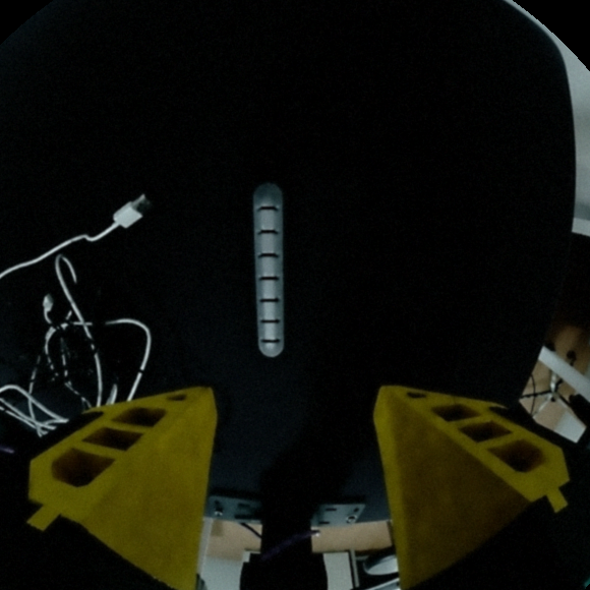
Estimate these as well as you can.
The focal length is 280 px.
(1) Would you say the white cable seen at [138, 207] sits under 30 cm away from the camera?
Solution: yes
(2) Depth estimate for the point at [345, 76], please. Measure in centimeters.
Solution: 15.3 cm or so.
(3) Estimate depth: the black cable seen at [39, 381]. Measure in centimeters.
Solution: Somewhere near 17.0 cm.
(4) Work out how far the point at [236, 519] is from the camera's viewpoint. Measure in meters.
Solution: Roughly 0.247 m from the viewpoint.
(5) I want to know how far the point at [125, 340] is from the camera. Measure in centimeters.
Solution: 20.4 cm, roughly.
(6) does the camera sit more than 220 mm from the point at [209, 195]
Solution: no
